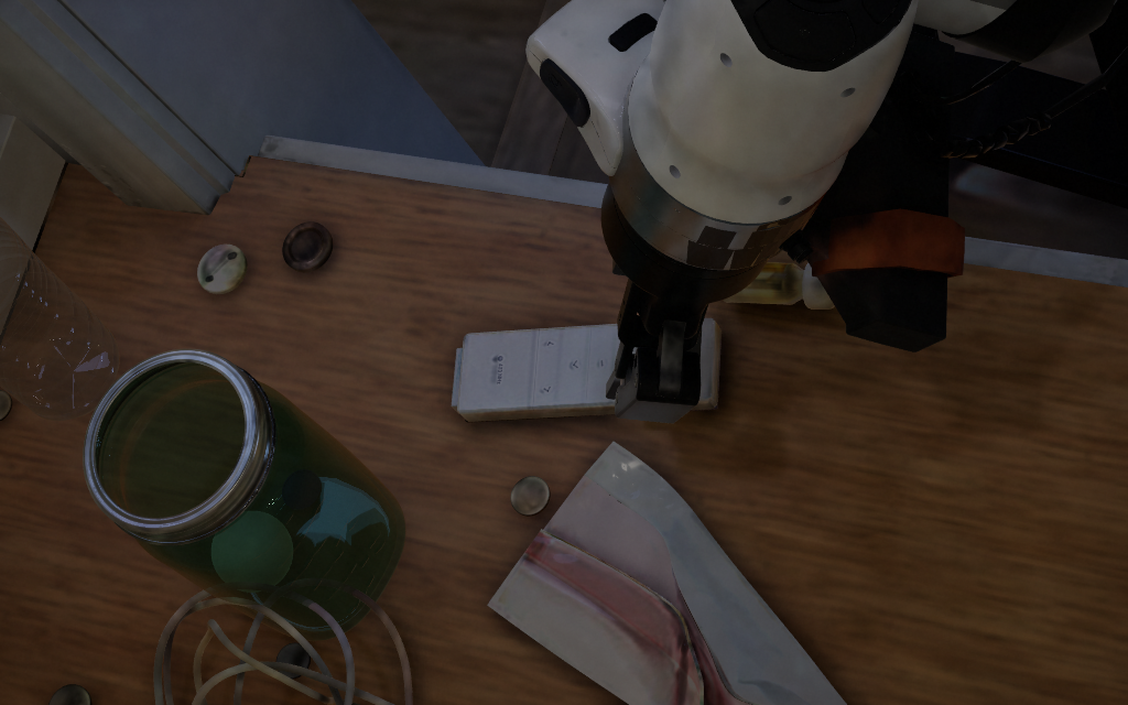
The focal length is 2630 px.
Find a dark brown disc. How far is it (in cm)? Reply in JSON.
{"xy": [311, 240], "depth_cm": 136.7}
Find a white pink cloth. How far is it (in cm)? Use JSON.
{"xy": [621, 608], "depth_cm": 122.3}
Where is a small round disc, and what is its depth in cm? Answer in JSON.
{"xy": [532, 497], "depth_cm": 127.1}
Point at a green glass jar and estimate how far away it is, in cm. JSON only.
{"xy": [195, 446], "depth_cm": 125.2}
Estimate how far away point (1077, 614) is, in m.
1.164
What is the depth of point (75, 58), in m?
1.265
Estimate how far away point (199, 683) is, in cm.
124.3
